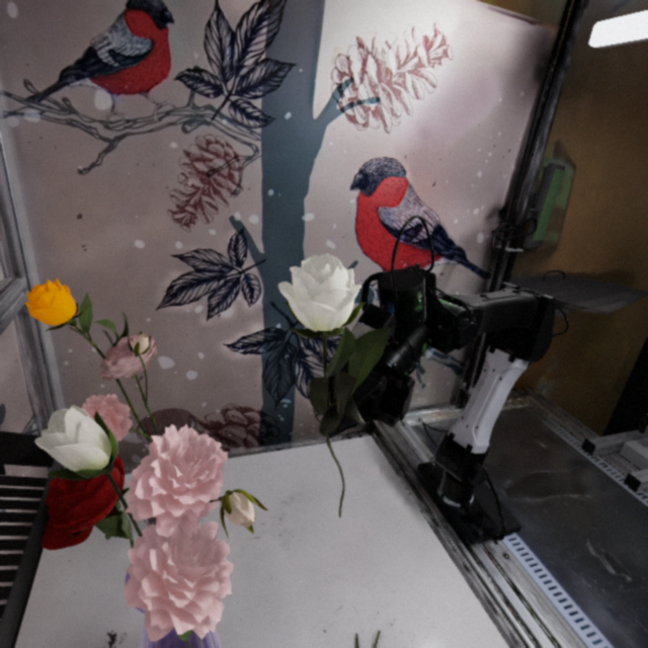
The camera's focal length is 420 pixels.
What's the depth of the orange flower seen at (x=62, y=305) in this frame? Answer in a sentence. By my estimate, the orange flower seen at (x=62, y=305) is 22.1 in from the camera.
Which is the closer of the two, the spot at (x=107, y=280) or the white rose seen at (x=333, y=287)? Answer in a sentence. Of the spot at (x=107, y=280) and the white rose seen at (x=333, y=287), the one in front from the camera's view is the white rose seen at (x=333, y=287).
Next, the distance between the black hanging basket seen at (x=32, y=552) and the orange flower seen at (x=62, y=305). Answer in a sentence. The distance from the black hanging basket seen at (x=32, y=552) to the orange flower seen at (x=62, y=305) is 13.1 in.
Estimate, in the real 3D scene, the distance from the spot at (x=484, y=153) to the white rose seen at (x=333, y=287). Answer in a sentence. The distance from the spot at (x=484, y=153) to the white rose seen at (x=333, y=287) is 29.7 in.
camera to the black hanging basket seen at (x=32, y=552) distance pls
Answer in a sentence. The depth at the black hanging basket seen at (x=32, y=552) is 13.0 in.
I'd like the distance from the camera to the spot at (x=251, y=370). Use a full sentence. The camera's distance to the spot at (x=251, y=370) comes out to 36.5 in.
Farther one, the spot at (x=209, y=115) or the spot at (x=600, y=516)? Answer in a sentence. From the camera's viewpoint, the farther of the spot at (x=209, y=115) and the spot at (x=600, y=516) is the spot at (x=600, y=516).
